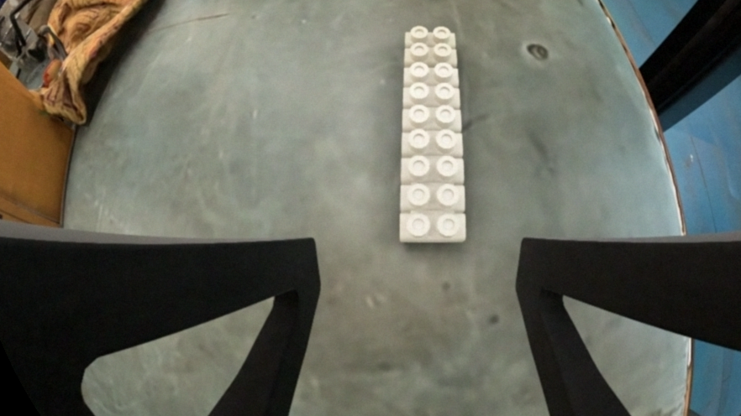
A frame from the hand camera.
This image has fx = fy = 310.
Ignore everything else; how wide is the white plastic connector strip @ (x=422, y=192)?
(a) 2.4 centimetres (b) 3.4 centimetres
a
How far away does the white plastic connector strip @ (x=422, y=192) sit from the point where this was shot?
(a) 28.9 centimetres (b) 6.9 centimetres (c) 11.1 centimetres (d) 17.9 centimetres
c
